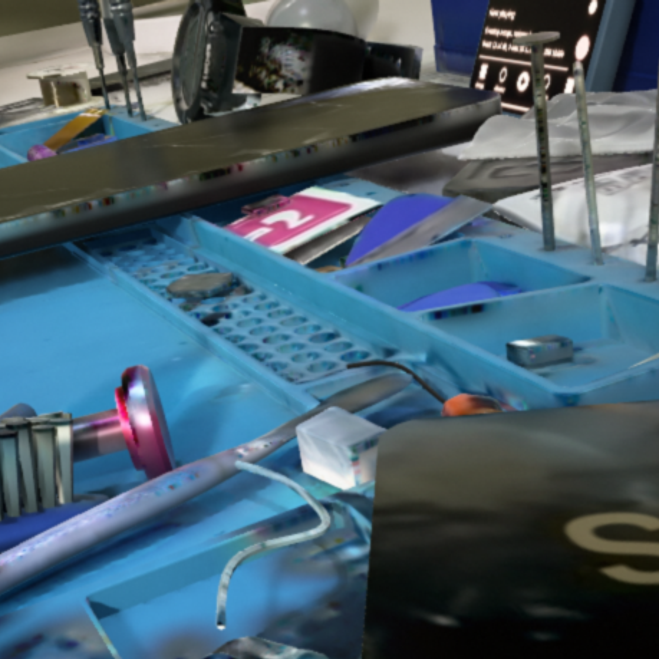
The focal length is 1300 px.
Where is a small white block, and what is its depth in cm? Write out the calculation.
Location: (335, 440)
Edges: (322, 480), (353, 413)
Apparent size = sqrt((353 - 322)^2 + (480 - 413)^2) = 74 px
Actual size ≈ 1.1 cm
Distance = focal length * actual size / apparent size = 1300 * 1.1 / 74 = 19.3 cm
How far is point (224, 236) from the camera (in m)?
0.30
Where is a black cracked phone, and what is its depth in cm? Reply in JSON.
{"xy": [221, 157], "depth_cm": 33.7}
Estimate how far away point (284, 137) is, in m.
0.35
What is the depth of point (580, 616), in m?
0.14
